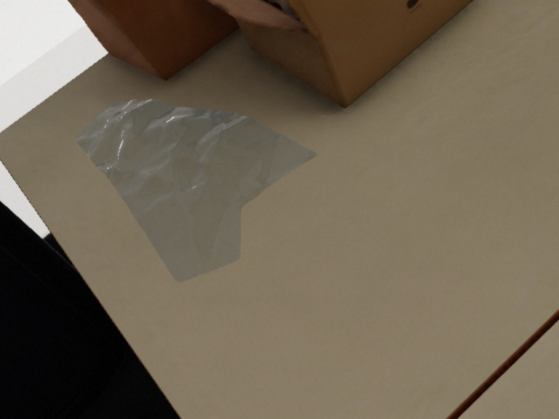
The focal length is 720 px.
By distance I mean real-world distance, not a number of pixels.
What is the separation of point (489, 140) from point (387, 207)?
68 mm

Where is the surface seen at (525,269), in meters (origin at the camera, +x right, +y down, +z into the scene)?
(0.117, 0.028, 0.338)

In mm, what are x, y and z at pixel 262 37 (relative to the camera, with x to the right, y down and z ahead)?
(-11, -111, 468)

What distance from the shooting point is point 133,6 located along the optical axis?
469 millimetres

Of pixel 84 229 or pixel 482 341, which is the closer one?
pixel 482 341

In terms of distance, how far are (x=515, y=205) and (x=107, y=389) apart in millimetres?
713

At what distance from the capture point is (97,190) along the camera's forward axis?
1.556 feet

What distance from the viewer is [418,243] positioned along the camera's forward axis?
0.367 m

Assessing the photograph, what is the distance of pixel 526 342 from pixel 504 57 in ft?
0.607

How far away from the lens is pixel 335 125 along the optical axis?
437mm

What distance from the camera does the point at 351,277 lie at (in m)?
0.368

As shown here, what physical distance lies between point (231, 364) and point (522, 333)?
141mm

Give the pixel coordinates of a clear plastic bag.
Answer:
(158, 154)

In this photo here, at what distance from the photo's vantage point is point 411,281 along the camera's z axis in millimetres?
355

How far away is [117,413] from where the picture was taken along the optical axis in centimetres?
97.7

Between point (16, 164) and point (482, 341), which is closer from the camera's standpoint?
point (482, 341)

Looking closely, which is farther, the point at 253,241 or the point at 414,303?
the point at 253,241

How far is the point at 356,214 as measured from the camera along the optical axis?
15.40 inches
